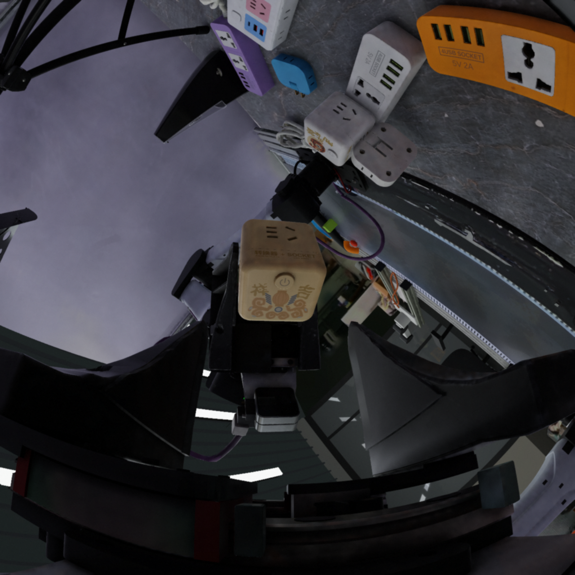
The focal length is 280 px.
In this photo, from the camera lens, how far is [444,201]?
1.096ft

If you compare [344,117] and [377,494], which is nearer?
[377,494]

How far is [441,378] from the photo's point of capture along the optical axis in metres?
0.064

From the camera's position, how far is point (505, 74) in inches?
3.96

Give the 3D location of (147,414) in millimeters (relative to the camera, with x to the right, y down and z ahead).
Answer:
(-44, 40, 75)

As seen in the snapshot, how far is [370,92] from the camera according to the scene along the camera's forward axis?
0.223 metres

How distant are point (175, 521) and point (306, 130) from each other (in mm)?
324

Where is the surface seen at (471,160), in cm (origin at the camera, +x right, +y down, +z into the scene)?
(19.3, -13.3, 23.1)

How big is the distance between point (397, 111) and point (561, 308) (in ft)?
1.091

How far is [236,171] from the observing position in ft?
2.519

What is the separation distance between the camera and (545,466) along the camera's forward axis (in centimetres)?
15.1

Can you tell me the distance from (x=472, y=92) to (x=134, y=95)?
675 mm

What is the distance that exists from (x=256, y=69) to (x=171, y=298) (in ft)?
2.445

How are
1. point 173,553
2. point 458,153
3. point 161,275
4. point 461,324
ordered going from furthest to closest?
point 161,275, point 461,324, point 458,153, point 173,553

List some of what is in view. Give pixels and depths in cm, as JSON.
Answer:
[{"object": "black music stand", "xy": [122, 42], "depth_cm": 23.2}, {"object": "white flat square plug", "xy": [380, 167], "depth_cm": 26.4}, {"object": "tan cube socket adapter", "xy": [266, 274], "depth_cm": 17.8}, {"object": "orange power strip", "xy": [458, 49], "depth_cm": 11.2}, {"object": "black metronome", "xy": [224, 84], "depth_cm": 42.1}, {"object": "white power strip", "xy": [386, 60], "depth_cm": 17.0}]

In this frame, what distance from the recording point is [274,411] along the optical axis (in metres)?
0.249

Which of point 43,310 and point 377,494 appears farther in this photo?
point 43,310

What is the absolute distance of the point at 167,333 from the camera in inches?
37.99
